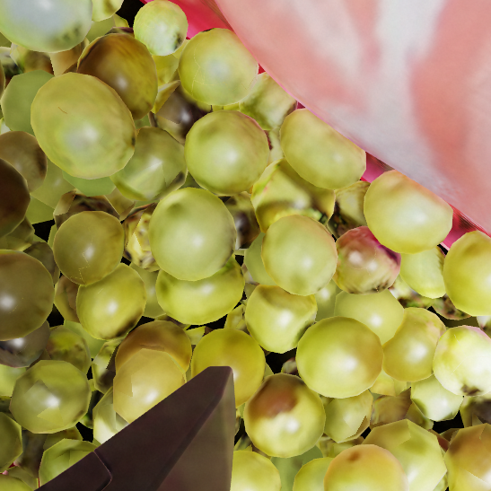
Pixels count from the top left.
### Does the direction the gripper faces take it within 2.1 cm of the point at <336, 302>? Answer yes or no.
no

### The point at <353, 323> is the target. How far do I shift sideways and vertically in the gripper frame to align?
right 1.1 cm / down 4.8 cm

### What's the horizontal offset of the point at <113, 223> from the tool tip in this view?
left 8.0 cm

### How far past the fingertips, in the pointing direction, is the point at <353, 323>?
13.3 cm

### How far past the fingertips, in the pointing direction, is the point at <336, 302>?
14.9 cm

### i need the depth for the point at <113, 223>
24.0 cm

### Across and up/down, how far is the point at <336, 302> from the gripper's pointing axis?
right 0.5 cm / down 4.5 cm

